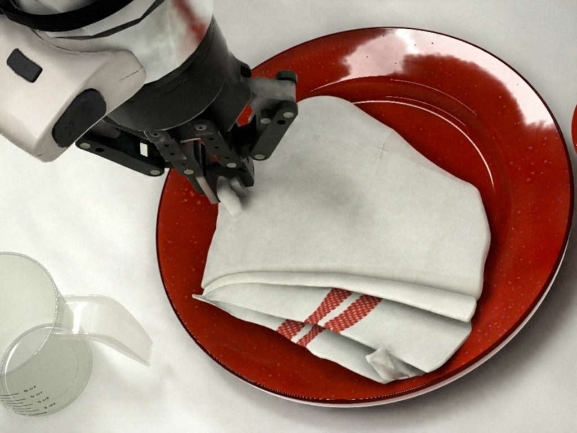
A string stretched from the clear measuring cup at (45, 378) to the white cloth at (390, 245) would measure 8.6 in.
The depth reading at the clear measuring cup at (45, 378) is 37.1 in.
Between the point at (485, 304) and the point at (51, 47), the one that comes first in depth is the point at (51, 47).
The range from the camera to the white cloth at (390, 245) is 36.4 in.
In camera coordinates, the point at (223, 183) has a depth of 36.7 in.
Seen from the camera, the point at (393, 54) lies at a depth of 40.2 in.
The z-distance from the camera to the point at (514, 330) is 35.7 in.
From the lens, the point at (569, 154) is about 37.5 in away.
